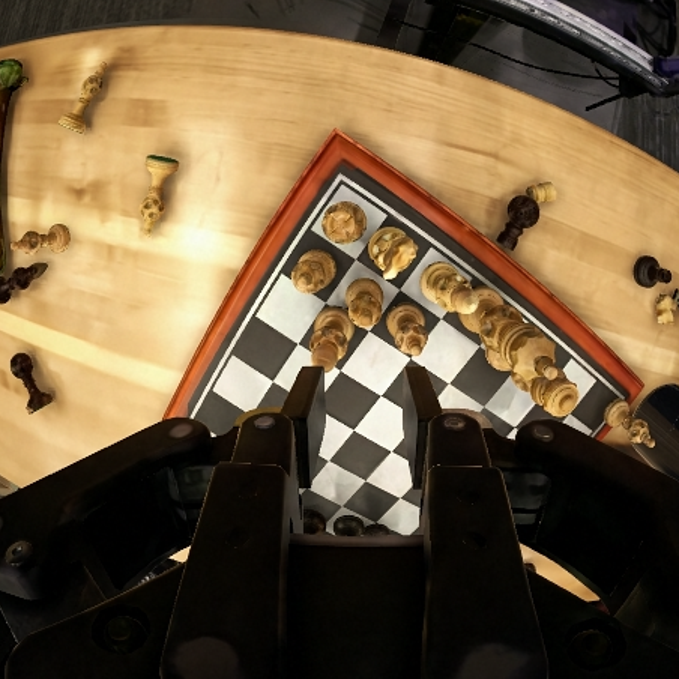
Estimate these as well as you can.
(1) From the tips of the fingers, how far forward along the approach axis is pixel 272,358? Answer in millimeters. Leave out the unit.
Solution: 169
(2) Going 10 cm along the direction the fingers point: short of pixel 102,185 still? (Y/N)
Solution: Y.
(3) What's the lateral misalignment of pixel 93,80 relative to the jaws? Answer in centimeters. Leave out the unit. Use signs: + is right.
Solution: -24.1
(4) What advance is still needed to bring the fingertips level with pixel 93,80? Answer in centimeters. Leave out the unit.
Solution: 16.8
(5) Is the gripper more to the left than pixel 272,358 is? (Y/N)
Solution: N.
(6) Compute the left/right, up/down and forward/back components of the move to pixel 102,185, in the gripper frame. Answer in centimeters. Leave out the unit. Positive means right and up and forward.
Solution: [-23.7, 10.2, 18.5]
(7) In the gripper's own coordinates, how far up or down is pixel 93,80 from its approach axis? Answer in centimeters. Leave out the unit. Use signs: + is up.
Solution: 20.1
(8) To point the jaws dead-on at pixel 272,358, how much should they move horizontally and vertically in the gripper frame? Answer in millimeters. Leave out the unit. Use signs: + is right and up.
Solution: [-74, -51]
